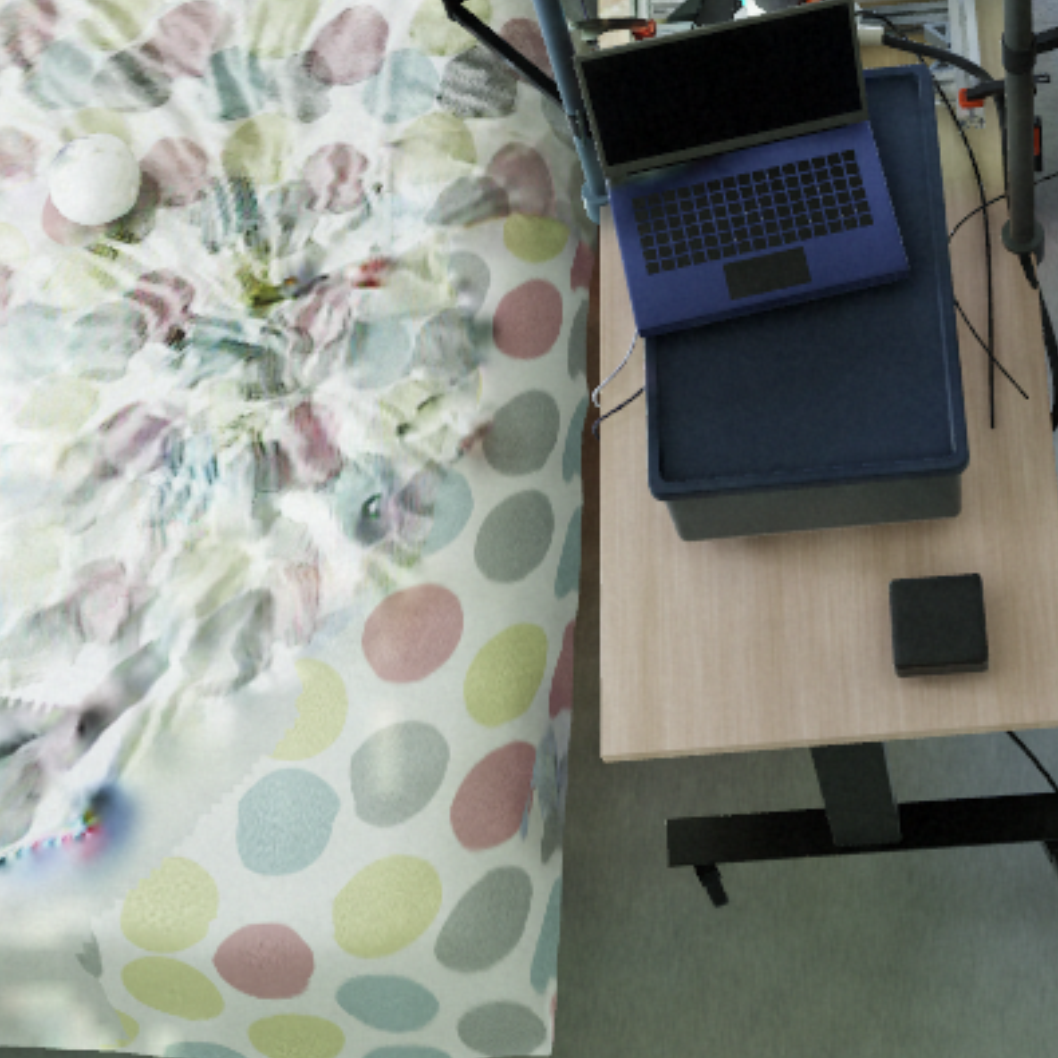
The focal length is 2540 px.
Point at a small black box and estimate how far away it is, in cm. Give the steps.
Position in the image: (922, 612)
Opposite edges: (934, 576), (942, 674)
Span in the image = √((942 - 934)² + (674 - 576)²) = 98 px
Physical span ≈ 12.5 cm
Distance from the camera = focal length · physical span / span in the image = 2540 · 12.5 / 98 = 324.0 cm
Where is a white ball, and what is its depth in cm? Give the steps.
Position in the image: (84, 164)
Opposite edges: (95, 133), (95, 224)
Span in the image = 224 - 133 = 91 px
Physical span ≈ 14.2 cm
Distance from the camera = focal length · physical span / span in the image = 2540 · 14.2 / 91 = 396.4 cm
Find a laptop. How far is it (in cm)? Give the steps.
Position in the image: (780, 164)
Opposite edges: (712, 24), (775, 307)
Span in the image = √((775 - 712)² + (307 - 24)²) = 290 px
Physical span ≈ 36.8 cm
Distance from the camera = focal length · physical span / span in the image = 2540 · 36.8 / 290 = 322.3 cm
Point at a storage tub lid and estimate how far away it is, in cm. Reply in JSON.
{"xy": [893, 421], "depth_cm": 316.6}
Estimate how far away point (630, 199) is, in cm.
331.2
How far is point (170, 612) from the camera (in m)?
3.668
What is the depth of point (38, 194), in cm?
404.6
